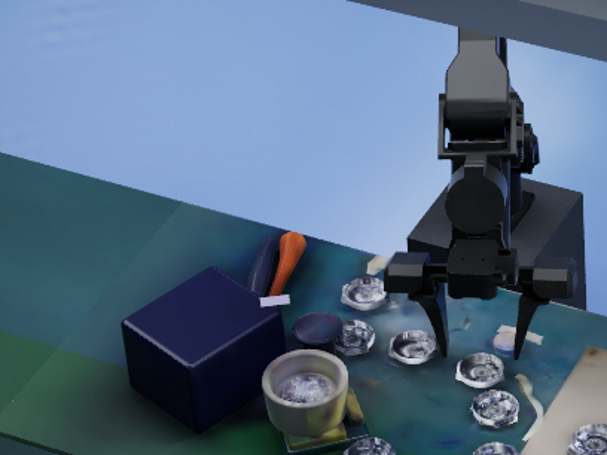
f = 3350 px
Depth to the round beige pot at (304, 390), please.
about 3.28 m
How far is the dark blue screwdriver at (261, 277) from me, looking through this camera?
about 3.47 m
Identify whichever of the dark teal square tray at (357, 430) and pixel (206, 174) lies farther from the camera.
pixel (206, 174)
